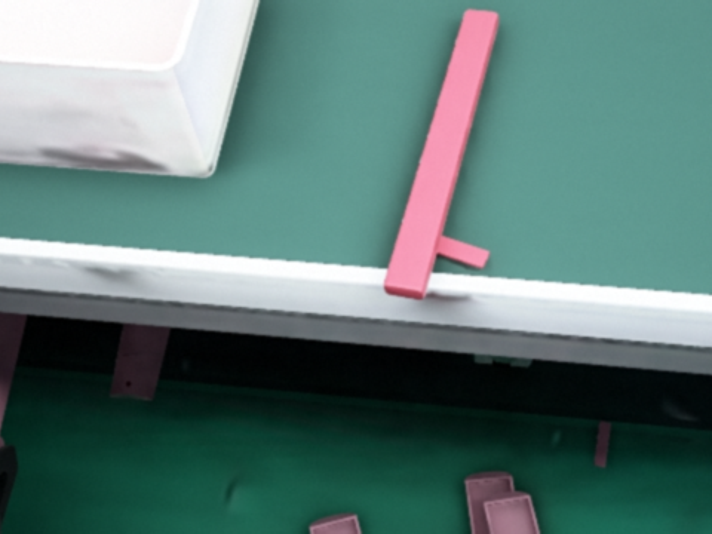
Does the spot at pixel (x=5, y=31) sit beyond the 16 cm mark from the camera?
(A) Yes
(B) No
A
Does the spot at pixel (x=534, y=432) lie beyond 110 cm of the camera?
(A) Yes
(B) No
B
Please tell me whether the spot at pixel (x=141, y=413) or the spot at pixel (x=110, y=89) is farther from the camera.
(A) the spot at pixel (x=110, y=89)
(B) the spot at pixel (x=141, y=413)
B
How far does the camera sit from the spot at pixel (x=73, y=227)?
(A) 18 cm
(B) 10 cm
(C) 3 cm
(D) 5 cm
A
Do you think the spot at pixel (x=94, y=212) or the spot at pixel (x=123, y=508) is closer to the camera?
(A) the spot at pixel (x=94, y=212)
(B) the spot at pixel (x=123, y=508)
A
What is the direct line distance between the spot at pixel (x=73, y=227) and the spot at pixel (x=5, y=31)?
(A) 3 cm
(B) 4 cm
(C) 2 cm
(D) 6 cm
D
